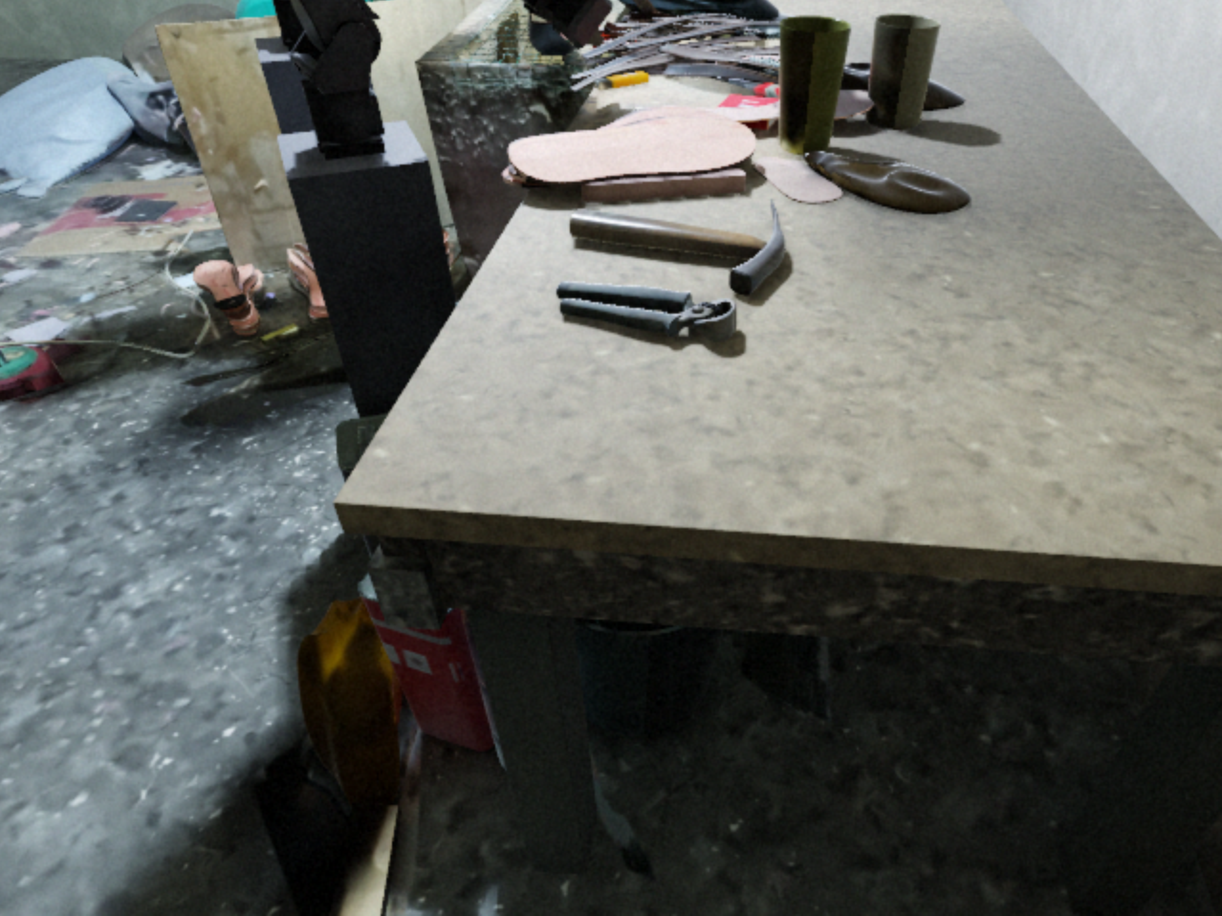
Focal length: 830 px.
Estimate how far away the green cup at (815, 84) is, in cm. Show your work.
Real span ≈ 6.4 cm
Opposite edges: (780, 84), (841, 85)
Span in the image = √((841 - 780)² + (85 - 84)²) = 61 px
Distance = focal length × real span / span in the image = 830 × 6.4 / 61 = 87.1 cm
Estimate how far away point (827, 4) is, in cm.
152.0
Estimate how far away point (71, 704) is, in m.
0.994
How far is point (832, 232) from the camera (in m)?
0.765
